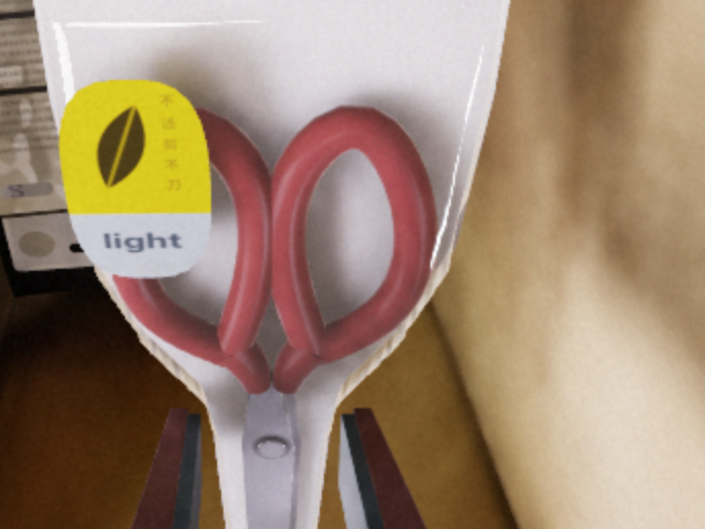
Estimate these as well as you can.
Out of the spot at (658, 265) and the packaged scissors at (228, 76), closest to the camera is the packaged scissors at (228, 76).
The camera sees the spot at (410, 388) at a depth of 40.7cm.
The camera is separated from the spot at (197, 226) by 15.2cm.
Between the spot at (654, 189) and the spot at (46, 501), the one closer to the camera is the spot at (654, 189).
